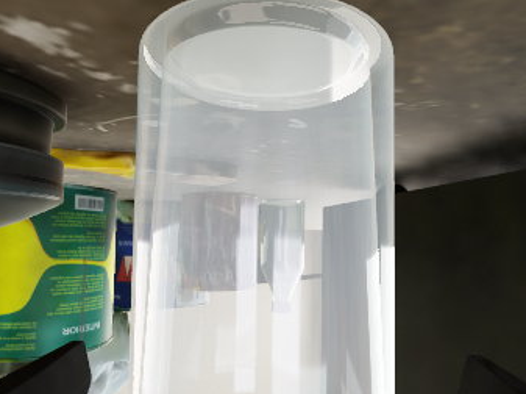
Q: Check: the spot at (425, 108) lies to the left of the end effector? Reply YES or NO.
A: NO
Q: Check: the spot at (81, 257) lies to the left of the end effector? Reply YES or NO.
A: YES
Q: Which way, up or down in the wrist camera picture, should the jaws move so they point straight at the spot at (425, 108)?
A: Up
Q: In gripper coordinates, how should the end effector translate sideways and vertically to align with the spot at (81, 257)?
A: Left: 0.239 metres / down: 0.165 metres
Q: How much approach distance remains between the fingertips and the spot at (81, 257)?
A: Roughly 0.339 metres
